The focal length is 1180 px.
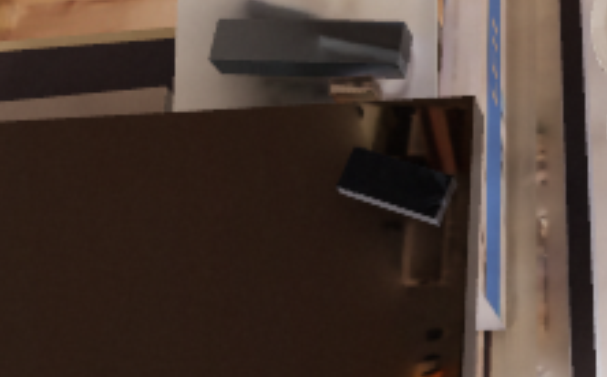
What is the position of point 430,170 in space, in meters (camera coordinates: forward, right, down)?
(1.012, 0.109, -0.015)

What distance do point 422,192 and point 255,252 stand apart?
16.1 centimetres

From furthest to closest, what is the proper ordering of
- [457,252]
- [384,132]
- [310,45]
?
1. [310,45]
2. [384,132]
3. [457,252]

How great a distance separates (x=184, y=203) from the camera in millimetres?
1100

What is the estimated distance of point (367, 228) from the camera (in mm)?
1030

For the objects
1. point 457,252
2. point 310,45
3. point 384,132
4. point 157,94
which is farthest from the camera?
point 157,94

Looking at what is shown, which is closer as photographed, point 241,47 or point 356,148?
point 356,148

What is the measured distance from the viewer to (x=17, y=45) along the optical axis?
150.3 centimetres

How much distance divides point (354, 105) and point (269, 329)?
0.713ft

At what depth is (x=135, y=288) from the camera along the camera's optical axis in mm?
1084

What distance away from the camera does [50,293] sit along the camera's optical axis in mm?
1111

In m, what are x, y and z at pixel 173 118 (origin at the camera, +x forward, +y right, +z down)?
(1.139, -0.123, -0.067)

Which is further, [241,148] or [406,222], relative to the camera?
[241,148]

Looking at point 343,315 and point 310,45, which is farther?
point 310,45

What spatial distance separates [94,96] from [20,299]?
0.794 feet

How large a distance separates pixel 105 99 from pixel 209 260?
0.27 meters

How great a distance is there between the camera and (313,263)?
3.396 ft

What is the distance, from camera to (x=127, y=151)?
114.3cm

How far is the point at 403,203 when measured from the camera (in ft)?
3.31

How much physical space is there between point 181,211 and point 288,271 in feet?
0.41

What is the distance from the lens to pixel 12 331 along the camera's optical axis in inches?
43.67

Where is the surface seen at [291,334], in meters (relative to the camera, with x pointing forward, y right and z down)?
(1.017, -0.010, 0.124)

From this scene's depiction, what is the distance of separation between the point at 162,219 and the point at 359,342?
229 millimetres
